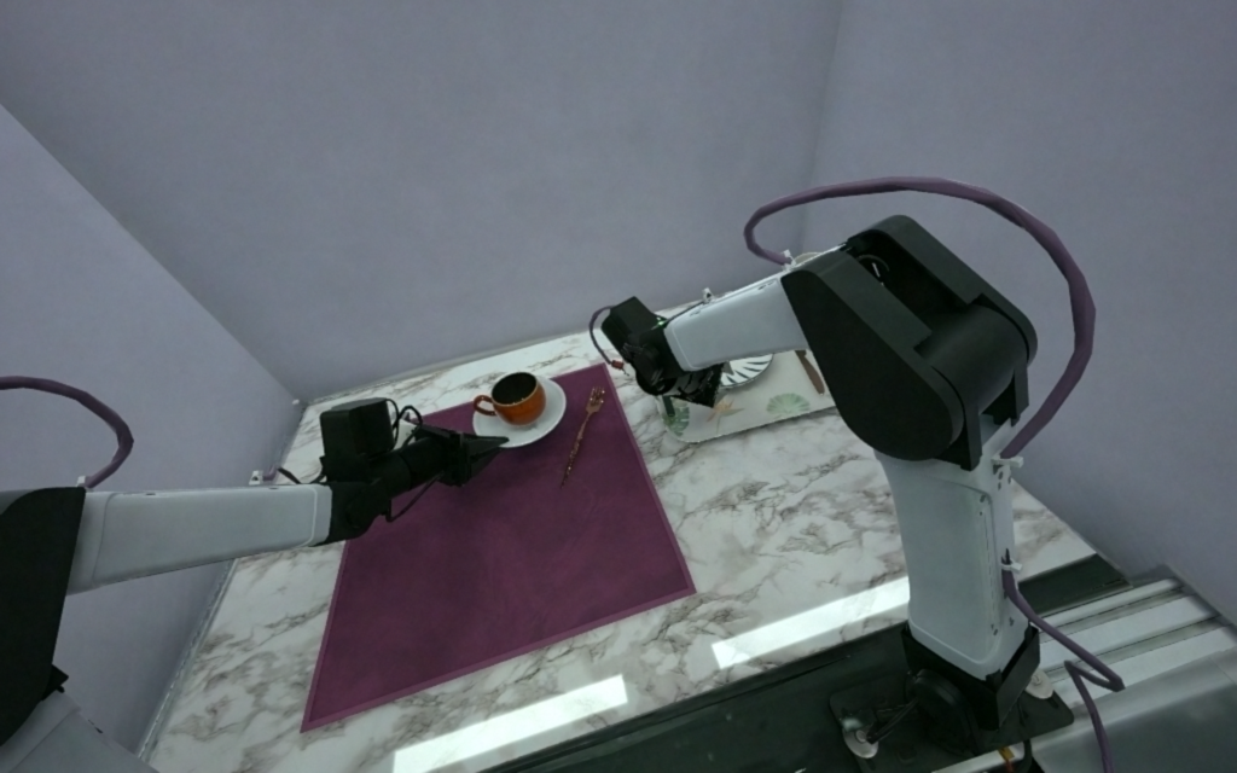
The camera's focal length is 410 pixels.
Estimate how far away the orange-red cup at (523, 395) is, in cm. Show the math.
Actual size ≈ 8.7 cm
Endpoints: (495, 416), (540, 383)
Size in the image = √((540 − 495)² + (416 − 383)²) = 56 px
Depth = focal length × actual size / size in the image = 410 × 8.7 / 56 = 63.7 cm
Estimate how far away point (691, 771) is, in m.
0.396
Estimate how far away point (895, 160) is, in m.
0.658
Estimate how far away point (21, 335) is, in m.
0.511
